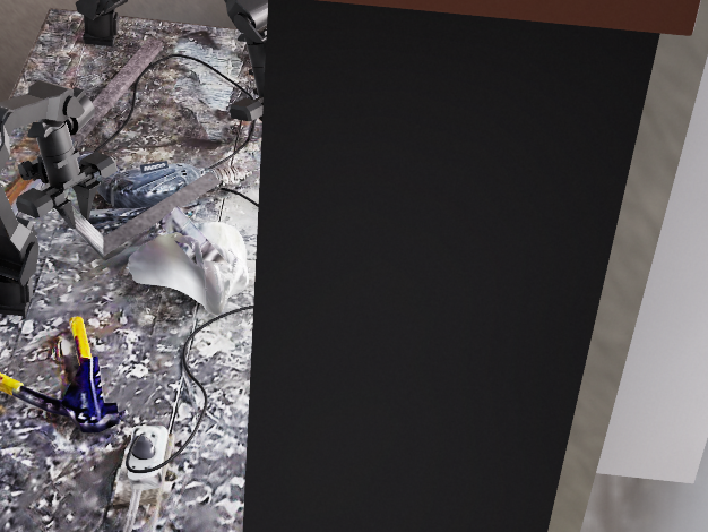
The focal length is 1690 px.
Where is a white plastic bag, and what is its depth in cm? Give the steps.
Pixel: (212, 290)
Opposite edges: (151, 240), (248, 281)
Apparent span = sqrt((248 - 151)^2 + (281 - 240)^2) = 105 px
True span: about 18.7 cm
Depth = focal length * true span / apparent span = 1690 * 18.7 / 105 = 301.0 cm
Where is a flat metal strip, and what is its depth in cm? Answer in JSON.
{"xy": [97, 241], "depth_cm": 298.1}
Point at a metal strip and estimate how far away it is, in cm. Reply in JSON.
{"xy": [98, 102], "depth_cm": 338.5}
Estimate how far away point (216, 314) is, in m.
2.928
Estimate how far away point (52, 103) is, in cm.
282.0
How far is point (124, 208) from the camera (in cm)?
312.1
